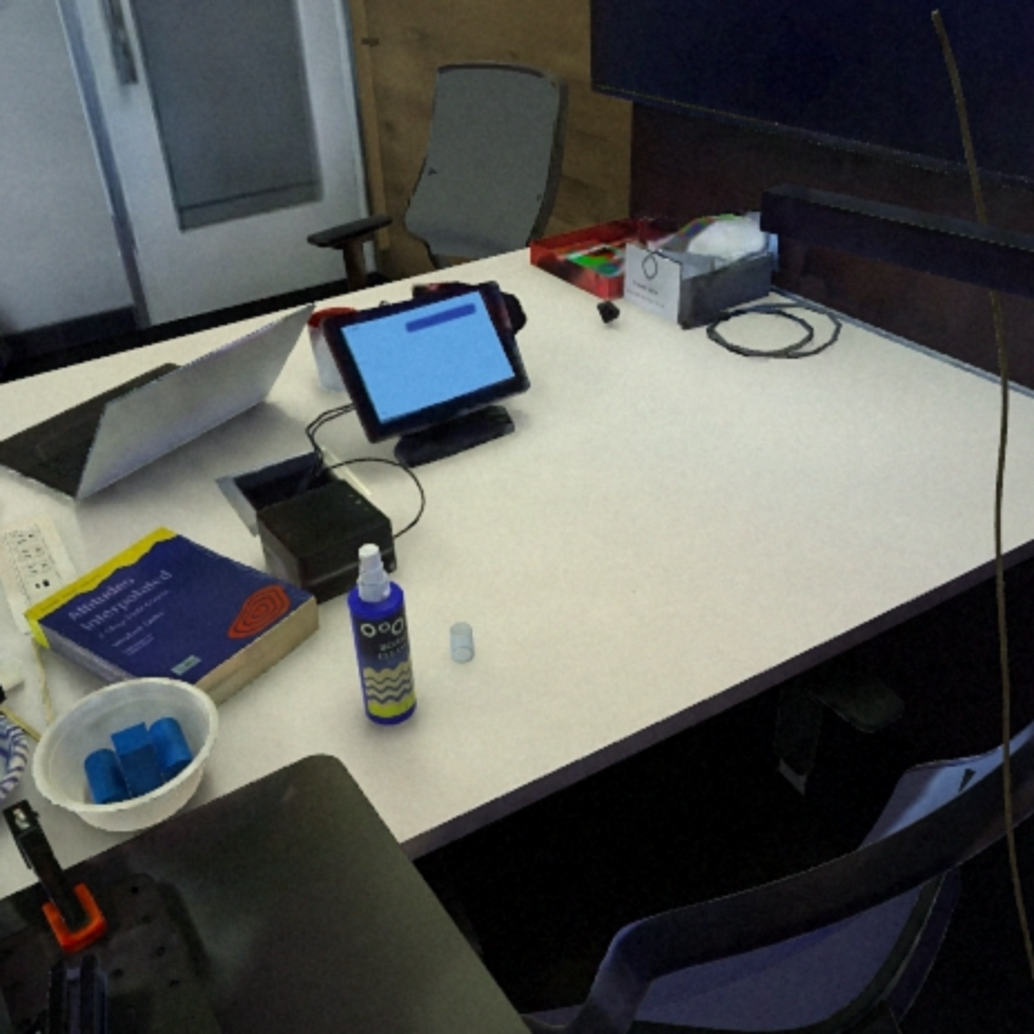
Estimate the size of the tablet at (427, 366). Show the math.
Actual size ≈ 21.8 cm
Edge pixels: (407, 301), (455, 454)
Size in the image = √((455 − 407)² + (454 − 301)²) = 160 px
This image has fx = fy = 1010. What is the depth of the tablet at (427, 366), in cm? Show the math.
Distance from the camera = focal length × actual size ÷ size in the image = 1010 × 21.8 ÷ 160 = 137.6 cm
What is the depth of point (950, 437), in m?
1.362
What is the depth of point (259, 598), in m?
1.060
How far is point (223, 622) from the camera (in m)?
1.029
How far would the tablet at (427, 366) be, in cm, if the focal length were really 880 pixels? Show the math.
Distance from the camera = focal length × actual size ÷ size in the image = 880 × 21.8 ÷ 160 = 119.9 cm
